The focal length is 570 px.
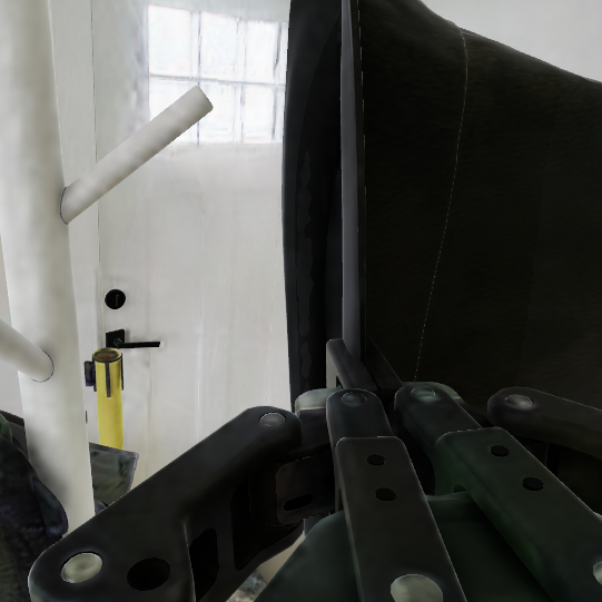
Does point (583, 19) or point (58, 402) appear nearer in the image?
point (58, 402)

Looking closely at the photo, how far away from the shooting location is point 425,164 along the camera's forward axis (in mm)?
174

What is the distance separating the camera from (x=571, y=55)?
1.58 m

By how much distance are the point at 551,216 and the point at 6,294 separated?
5.273ft

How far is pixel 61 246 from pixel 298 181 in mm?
148

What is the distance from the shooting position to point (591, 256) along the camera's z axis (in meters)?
0.21

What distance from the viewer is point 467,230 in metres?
0.18

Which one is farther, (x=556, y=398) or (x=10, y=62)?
(x=10, y=62)

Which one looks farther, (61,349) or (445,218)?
(61,349)

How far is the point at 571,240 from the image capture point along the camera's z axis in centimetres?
20.4

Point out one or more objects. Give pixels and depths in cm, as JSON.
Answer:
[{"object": "white coat stand", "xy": [21, 61], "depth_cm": 29.3}]

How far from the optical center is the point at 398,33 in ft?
0.58

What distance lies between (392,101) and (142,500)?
0.426 feet

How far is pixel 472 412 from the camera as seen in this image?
129mm

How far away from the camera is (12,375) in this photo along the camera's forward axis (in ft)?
5.29

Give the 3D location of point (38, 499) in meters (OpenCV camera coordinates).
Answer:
(-0.167, 0.126, 0.356)

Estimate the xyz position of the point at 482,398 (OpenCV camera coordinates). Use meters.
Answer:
(0.063, 0.034, 0.208)

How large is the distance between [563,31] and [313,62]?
1.61 m
